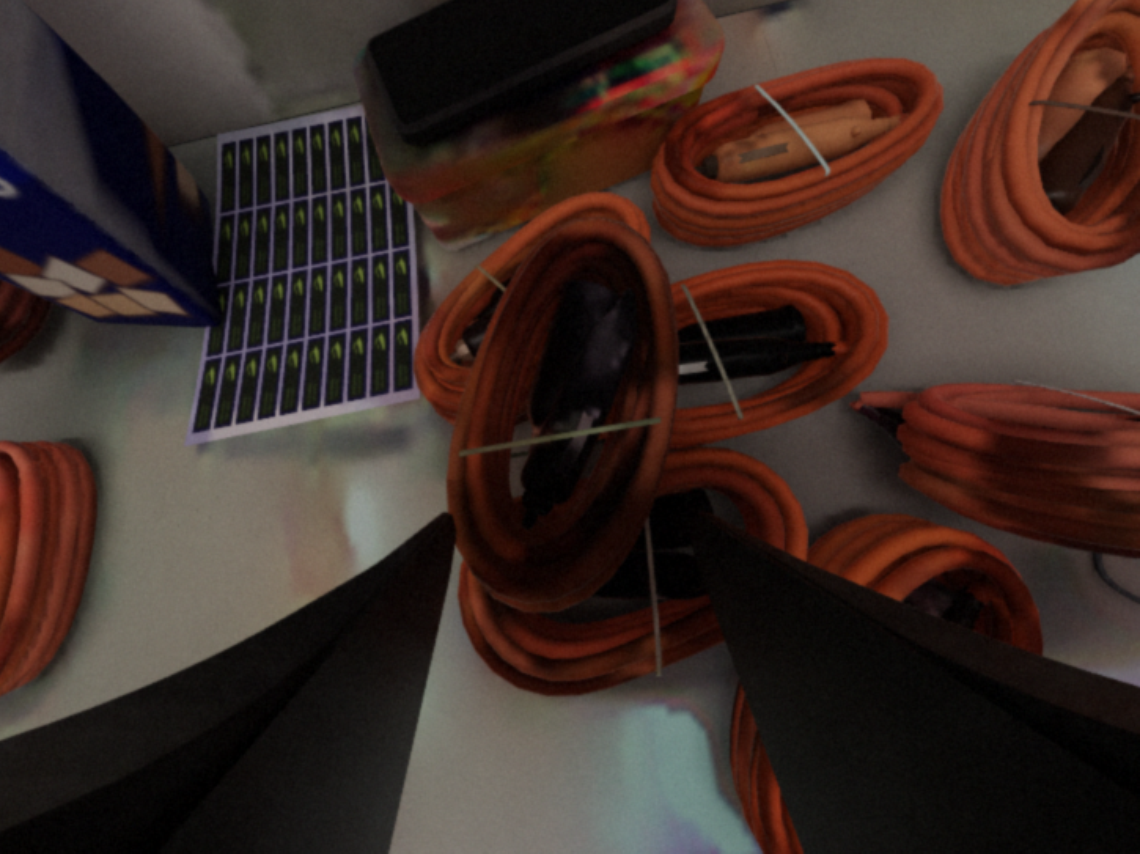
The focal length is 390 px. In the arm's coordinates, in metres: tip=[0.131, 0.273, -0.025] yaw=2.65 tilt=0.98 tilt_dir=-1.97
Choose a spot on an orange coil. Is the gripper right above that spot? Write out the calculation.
Orange coil: pixel (626, 351)
Where the gripper would land: (576, 517)
Gap right in the picture ≈ 0.020 m
Gap up in the picture ≈ 0.060 m
Picture right, in the arm's axes = (cos(yaw), sin(yaw)) = (cos(2.65), sin(2.65)) = (-0.882, 0.472)
Picture up, in the arm's axes = (-sin(yaw), cos(yaw)) = (-0.472, -0.882)
Move = gap right × picture right + gap up × picture up = 0.020 × (-0.882, 0.472) + 0.060 × (-0.472, -0.882) = (-0.046, -0.043) m
Target = tip + move = (0.131, 0.273) + (-0.046, -0.043) = (0.085, 0.230) m
Distance to move = √((-0.046)² + (-0.043)²) = 0.063 m
Lined up (within 0.02 m)? 0.063 ≥ 0.02, so no
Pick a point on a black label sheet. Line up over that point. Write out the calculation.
Black label sheet: pixel (337, 211)
Where the gripper would land: (576, 517)
Gap right in the picture ≈ -0.157 m
Gap up in the picture ≈ 0.193 m
Picture right, in the arm's axes = (cos(yaw), sin(yaw)) = (cos(2.65), sin(2.65)) = (-0.882, 0.472)
Picture up, in the arm's axes = (-sin(yaw), cos(yaw)) = (-0.472, -0.882)
Move = gap right × picture right + gap up × picture up = -0.157 × (-0.882, 0.472) + 0.193 × (-0.472, -0.882) = (0.047, -0.244) m
Target = tip + move = (0.131, 0.273) + (0.047, -0.244) = (0.178, 0.029) m
Distance to move = √(0.047² + (-0.244)²) = 0.248 m
Lined up before moving (within 0.02 m)? 0.248 ≥ 0.02, so no
